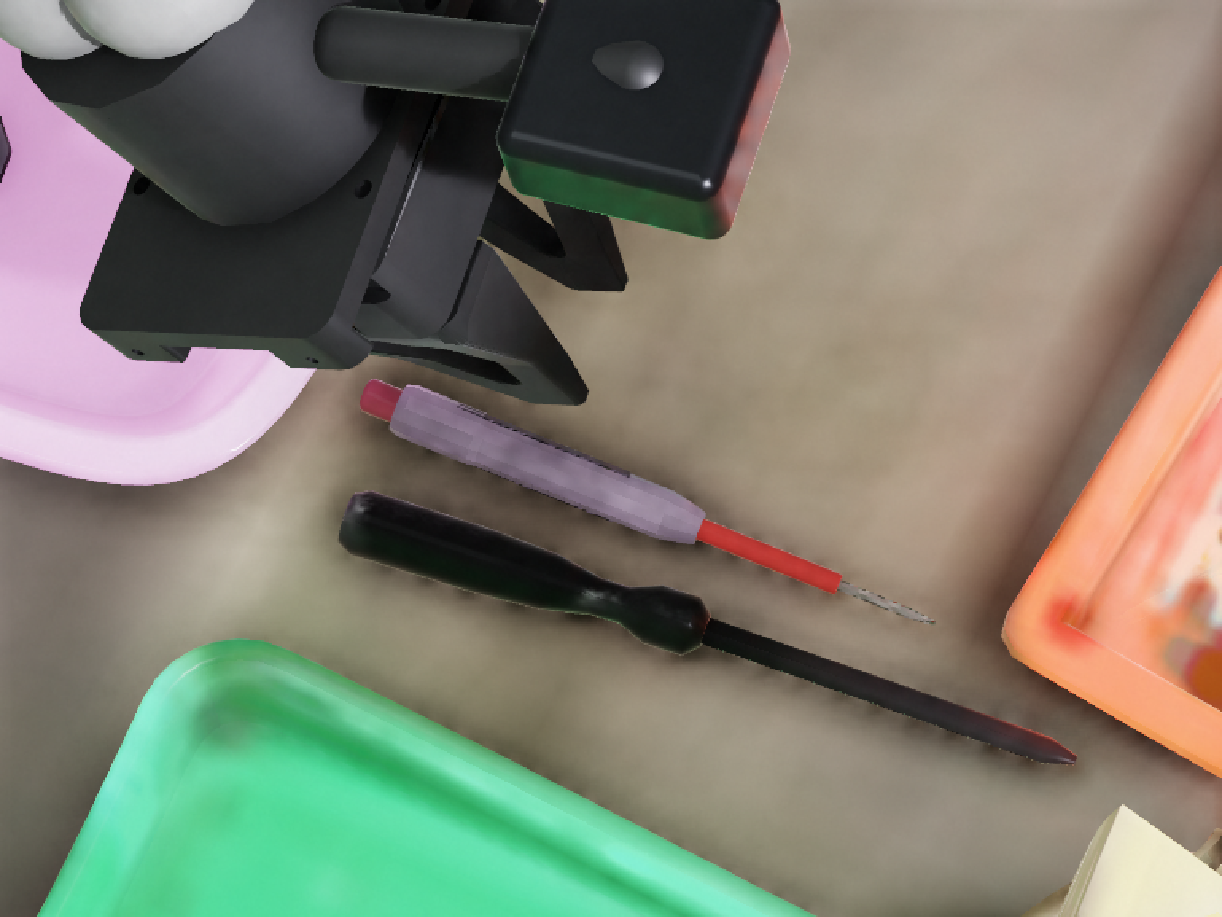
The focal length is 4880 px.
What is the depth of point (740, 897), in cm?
99.9
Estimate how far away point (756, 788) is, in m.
1.03
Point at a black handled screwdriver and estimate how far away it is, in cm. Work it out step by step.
Position in the image: (498, 562)
Edges: (343, 517), (1061, 744)
Span in pixels = √((1061 - 343)² + (744 - 517)²) = 753 px
Physical span ≈ 15.9 cm
Depth = focal length × physical span / span in pixels = 4880 × 15.9 / 753 = 103.0 cm
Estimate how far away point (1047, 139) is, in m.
1.08
